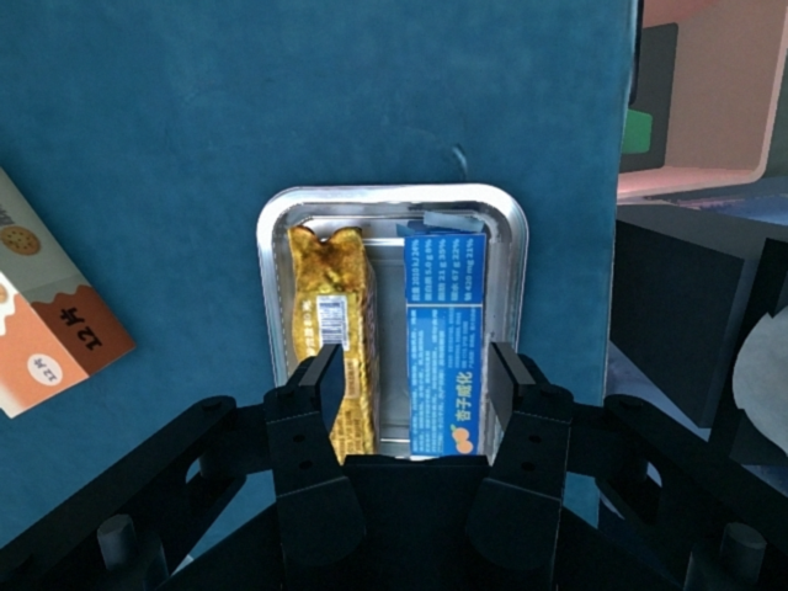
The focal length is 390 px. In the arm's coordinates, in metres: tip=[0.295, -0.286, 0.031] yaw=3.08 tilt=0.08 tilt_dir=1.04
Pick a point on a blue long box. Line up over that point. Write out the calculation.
Blue long box: at (443, 402)
Spot straight below the gripper: (420, 291)
Gap right in the image ~ 0.015 m
Gap up in the image ~ -0.078 m
Image right, in the arm's axes = (cos(yaw), sin(yaw)) = (cos(3.08), sin(3.08)) = (-0.998, 0.062)
Image up, in the arm's axes = (-sin(yaw), cos(yaw)) = (-0.062, -0.998)
Move = gap right * image right + gap up * image up = 0.015 * (-0.998, 0.062) + (-0.078) * (-0.062, -0.998) = (-0.010, 0.079) m
Goal = tip + move = (0.295, -0.286) + (-0.010, 0.079) = (0.285, -0.207) m
Distance to move = sqrt((-0.010)**2 + 0.079**2) = 0.080 m
Lined up already (within 0.02 m)? 0.080 >= 0.02, so no
